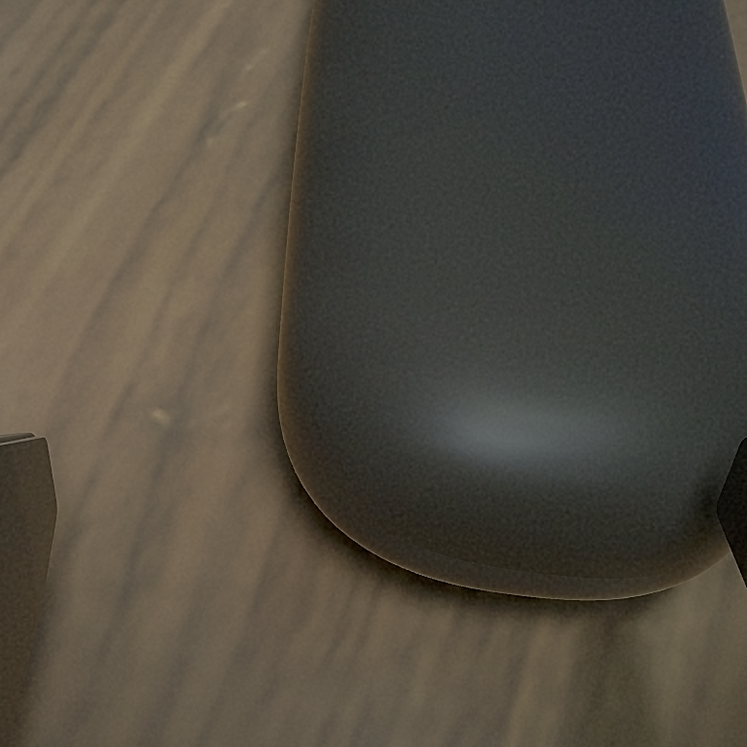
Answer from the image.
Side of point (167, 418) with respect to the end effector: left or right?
left
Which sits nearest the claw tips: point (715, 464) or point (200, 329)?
point (715, 464)
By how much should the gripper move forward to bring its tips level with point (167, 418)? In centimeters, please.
3.8 centimeters
